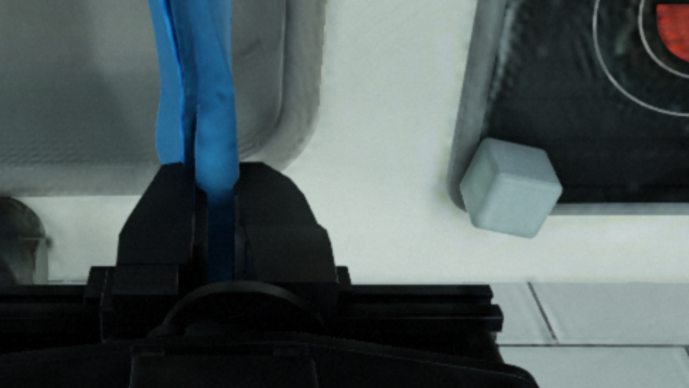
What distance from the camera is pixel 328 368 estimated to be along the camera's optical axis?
0.493ft

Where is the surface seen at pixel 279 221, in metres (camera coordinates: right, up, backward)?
(-0.012, -0.005, -0.178)

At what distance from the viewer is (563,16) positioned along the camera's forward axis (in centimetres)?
32.1

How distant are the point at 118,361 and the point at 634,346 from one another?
10.85 inches

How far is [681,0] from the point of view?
0.32m

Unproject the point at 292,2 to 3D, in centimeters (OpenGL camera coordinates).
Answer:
(-1.7, 6.3, -30.8)

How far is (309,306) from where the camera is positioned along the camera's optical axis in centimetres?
15.6

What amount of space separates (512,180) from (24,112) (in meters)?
0.19

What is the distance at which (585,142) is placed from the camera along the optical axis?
35.4 cm

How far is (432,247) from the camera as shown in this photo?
1.263ft

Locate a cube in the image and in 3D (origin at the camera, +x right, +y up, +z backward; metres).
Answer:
(514, 187), at (0.057, 0.002, -0.332)

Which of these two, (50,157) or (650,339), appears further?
(650,339)

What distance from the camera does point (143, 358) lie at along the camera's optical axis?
143 mm

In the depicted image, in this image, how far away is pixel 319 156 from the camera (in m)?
0.35

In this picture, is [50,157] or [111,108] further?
[111,108]

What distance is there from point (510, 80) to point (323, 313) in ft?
0.64

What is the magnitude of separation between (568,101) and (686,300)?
0.11 metres
